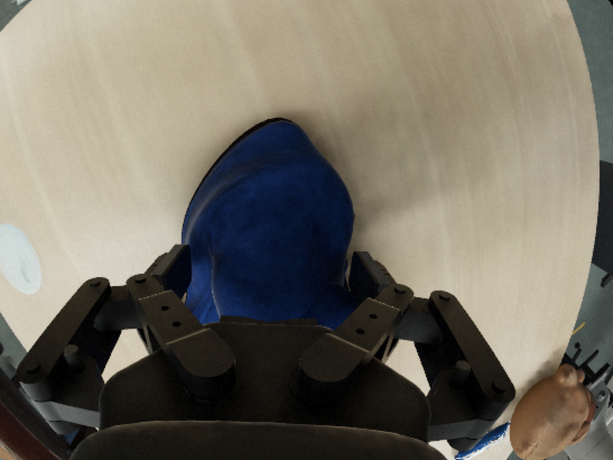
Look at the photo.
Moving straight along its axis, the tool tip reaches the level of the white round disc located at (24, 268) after 3 cm.
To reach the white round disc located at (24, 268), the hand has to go left.
